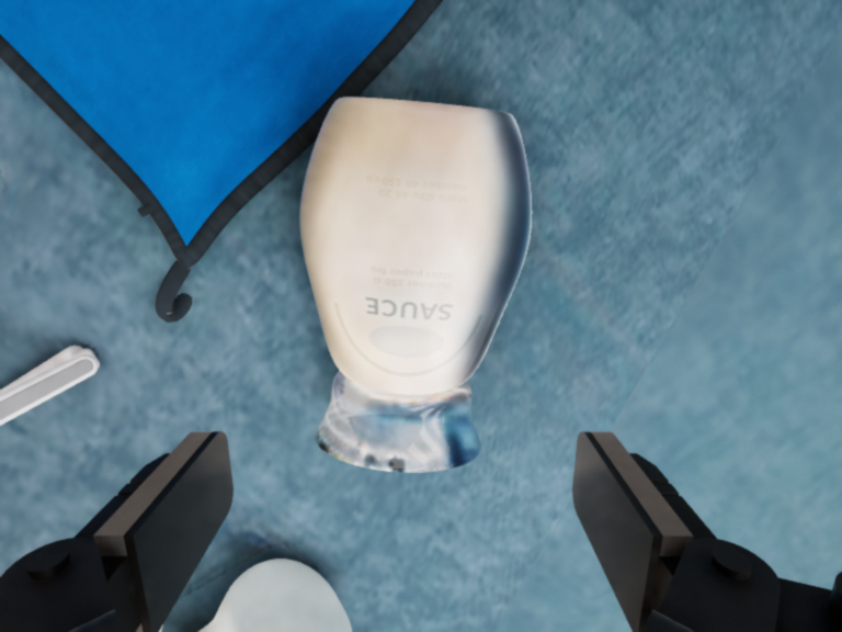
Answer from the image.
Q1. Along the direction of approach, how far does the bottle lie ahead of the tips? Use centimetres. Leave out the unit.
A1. 6.5

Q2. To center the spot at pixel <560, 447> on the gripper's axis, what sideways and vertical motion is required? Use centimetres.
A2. right by 8.1, down by 7.1

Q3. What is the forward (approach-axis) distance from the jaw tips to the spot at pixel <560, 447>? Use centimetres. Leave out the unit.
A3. 11.9

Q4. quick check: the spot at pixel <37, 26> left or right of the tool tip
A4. left

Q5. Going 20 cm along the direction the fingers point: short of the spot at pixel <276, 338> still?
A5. No.

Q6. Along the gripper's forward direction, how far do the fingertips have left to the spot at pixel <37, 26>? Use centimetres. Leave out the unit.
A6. 10.5

